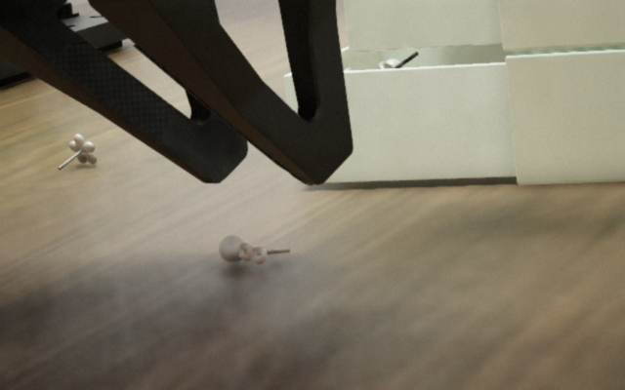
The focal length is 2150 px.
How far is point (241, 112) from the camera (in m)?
0.469
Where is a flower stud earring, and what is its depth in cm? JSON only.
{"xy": [83, 157], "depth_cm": 67.6}
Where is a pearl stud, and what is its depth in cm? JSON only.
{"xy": [230, 244], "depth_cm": 51.4}
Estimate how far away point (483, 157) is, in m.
0.576
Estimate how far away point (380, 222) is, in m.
0.546
